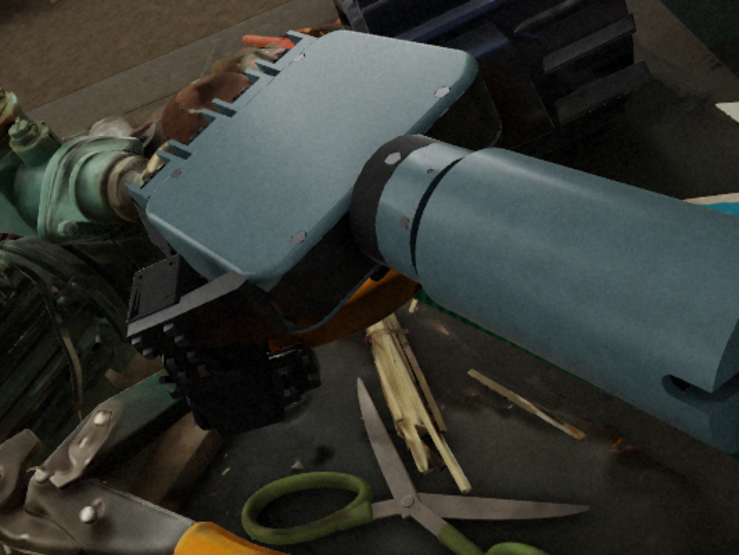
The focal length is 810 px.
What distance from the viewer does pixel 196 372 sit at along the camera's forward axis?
0.25m

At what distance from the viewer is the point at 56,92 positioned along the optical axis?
1073mm

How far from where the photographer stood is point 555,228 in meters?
0.19

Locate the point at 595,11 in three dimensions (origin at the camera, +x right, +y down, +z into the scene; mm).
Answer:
(147, -173, 535)

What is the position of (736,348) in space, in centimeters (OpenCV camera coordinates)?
(7.1, 1.4, 16.0)

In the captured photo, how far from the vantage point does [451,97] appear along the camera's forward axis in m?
0.26

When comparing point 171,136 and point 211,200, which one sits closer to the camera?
point 211,200

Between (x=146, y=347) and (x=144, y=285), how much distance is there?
0.02 metres

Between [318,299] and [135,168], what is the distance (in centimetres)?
28.0

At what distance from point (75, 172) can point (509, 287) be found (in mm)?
367

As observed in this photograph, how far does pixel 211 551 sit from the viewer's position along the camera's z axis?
30.2cm

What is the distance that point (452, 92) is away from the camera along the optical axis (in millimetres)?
259

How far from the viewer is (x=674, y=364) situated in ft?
0.54

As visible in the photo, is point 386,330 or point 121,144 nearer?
point 121,144

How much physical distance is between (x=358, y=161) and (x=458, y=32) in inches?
12.13

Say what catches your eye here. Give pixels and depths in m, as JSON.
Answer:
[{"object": "green handled scissors", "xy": [422, 511], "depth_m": 0.477}, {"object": "thin stick", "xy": [546, 416], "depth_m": 0.496}]

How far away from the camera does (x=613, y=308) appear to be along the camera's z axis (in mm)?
174

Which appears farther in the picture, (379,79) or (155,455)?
(155,455)
